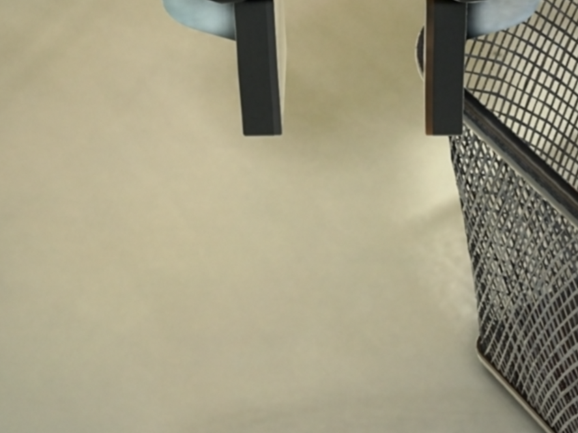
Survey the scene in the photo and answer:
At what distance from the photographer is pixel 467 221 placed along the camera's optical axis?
0.524 metres

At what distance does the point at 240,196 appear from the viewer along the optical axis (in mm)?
615

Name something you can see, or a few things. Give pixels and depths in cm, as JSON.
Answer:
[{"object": "gray pen holder", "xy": [576, 383], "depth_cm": 51.8}]

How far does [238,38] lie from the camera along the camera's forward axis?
1.273 feet

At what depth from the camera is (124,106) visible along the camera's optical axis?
0.638 metres

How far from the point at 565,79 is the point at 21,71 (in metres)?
0.152

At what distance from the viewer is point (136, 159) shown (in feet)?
2.049

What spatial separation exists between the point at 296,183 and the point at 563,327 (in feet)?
0.280

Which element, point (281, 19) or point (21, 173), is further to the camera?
point (21, 173)

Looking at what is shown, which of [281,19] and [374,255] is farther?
[374,255]

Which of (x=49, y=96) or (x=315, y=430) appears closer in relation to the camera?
(x=315, y=430)

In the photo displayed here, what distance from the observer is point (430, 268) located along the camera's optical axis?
23.48 inches

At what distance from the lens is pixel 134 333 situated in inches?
23.00

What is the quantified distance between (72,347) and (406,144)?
0.110 metres

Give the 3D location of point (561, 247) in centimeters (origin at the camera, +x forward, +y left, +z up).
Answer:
(48.5, -5.7, -0.6)

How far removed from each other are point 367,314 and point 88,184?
0.286ft

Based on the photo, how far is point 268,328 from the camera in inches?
23.00

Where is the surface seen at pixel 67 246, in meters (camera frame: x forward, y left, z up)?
(0.604, 0.058, -0.008)
